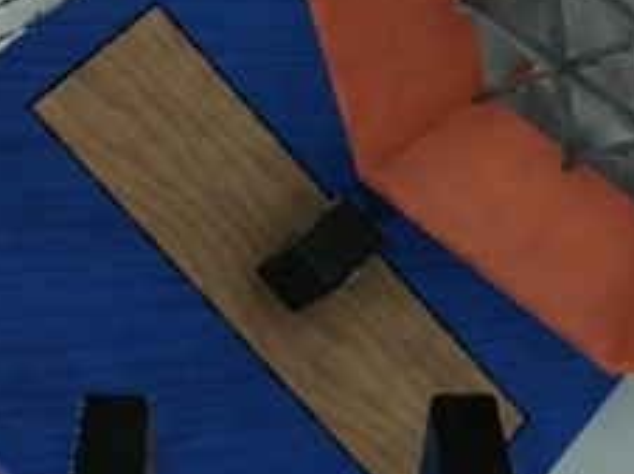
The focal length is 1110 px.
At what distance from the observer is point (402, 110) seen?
0.205m

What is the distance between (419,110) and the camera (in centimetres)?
20.7

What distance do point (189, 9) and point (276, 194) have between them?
4.2 cm

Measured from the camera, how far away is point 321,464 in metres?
0.217

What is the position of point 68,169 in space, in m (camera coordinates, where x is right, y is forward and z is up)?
(-0.047, 0.211, 0.013)

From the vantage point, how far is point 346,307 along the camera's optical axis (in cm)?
22.8

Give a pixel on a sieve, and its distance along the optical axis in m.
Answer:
(396, 79), 0.201 m

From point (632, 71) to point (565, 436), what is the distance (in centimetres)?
8.3

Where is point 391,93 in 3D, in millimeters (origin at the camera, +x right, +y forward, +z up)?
(13, 203, 25)

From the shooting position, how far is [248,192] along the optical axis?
0.741 feet

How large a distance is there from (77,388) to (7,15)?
0.186 m

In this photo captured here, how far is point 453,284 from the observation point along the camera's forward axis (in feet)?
0.787

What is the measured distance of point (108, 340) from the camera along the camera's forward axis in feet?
0.676

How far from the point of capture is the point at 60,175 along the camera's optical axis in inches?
8.29
